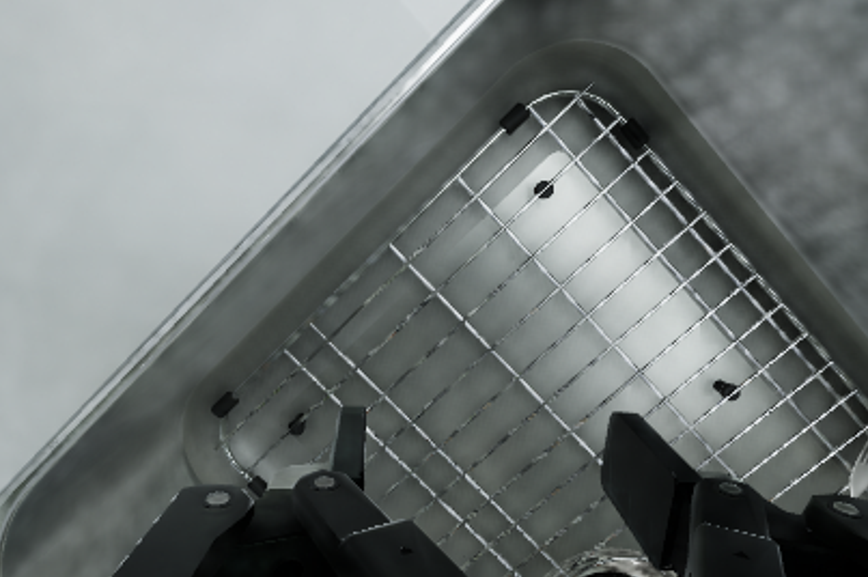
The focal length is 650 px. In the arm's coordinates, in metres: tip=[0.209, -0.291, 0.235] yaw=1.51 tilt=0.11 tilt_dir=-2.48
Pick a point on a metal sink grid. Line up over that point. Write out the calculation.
Metal sink grid: pixel (634, 128)
Where the gripper would land: (443, 288)
Error right in the picture: about 0.111 m
Error up in the picture: about 0.108 m
Picture right, in the arm's axes = (cos(yaw), sin(yaw)) = (cos(1.51), sin(1.51)) = (0.061, 0.998)
Picture up, in the arm's axes = (-sin(yaw), cos(yaw)) = (-0.998, 0.061)
Move = error right * picture right + error up * picture up = 0.111 * (0.061, 0.998) + 0.108 * (-0.998, 0.061) = (-0.101, 0.117) m
Goal = tip + move = (0.209, -0.291) + (-0.101, 0.117) = (0.108, -0.174) m
Distance to move = sqrt((-0.101)^2 + 0.117^2) = 0.155 m
Lined up already (within 0.02 m)? 0.155 >= 0.02, so no
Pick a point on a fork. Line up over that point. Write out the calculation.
Fork: pixel (858, 485)
Where the gripper would land: (443, 288)
Error right in the picture: about 0.292 m
Error up in the picture: about -0.118 m
Picture right, in the arm's axes = (cos(yaw), sin(yaw)) = (cos(1.51), sin(1.51)) = (0.061, 0.998)
Picture up, in the arm's axes = (-sin(yaw), cos(yaw)) = (-0.998, 0.061)
Move = error right * picture right + error up * picture up = 0.292 * (0.061, 0.998) + (-0.118) * (-0.998, 0.061) = (0.136, 0.284) m
Goal = tip + move = (0.209, -0.291) + (0.136, 0.284) = (0.345, -0.007) m
Distance to move = sqrt(0.136^2 + 0.284^2) = 0.315 m
Lined up already (within 0.02 m)? 0.315 >= 0.02, so no
